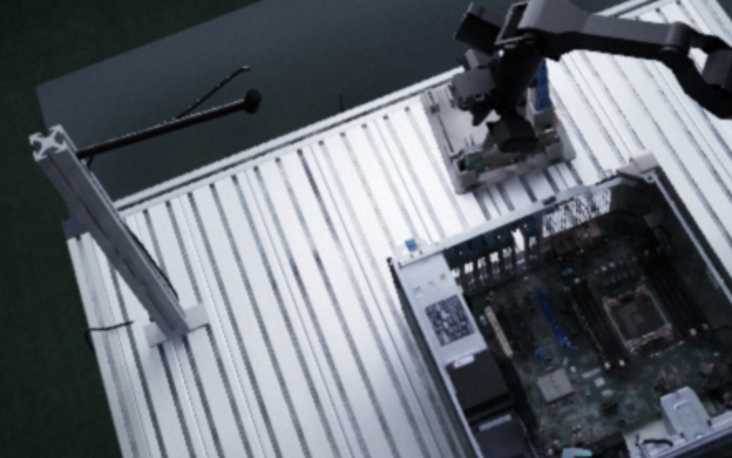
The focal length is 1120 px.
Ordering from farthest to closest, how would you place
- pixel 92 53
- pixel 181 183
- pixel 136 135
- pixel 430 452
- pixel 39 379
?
pixel 92 53 → pixel 39 379 → pixel 181 183 → pixel 430 452 → pixel 136 135

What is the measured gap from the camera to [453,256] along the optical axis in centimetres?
161.8

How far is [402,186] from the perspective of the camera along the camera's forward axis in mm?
1863

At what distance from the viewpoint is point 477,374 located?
1489 mm

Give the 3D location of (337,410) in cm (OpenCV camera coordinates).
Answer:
(-4.2, 27.1, 167.9)

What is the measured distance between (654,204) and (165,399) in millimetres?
799

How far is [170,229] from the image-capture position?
1892mm

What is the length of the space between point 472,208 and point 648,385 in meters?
0.413

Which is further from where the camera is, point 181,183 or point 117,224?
point 181,183

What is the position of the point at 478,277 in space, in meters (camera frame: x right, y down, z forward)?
(0.170, 0.074, 1.685)

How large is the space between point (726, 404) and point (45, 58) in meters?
2.381

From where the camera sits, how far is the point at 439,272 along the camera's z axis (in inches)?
62.05

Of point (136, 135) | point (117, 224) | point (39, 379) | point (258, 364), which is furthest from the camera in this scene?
point (39, 379)

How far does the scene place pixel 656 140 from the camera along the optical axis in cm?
183.0

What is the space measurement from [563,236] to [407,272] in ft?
0.923

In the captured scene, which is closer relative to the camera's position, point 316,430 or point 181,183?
point 316,430

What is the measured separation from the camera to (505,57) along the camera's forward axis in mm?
1589

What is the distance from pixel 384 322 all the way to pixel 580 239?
327 mm

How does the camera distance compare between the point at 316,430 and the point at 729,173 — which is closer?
the point at 316,430

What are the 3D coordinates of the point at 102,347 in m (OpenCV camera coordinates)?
(-0.418, 0.188, 1.798)

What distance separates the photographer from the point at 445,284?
5.134 ft

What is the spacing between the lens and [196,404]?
172.2 centimetres

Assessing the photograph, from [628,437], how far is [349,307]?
471 millimetres
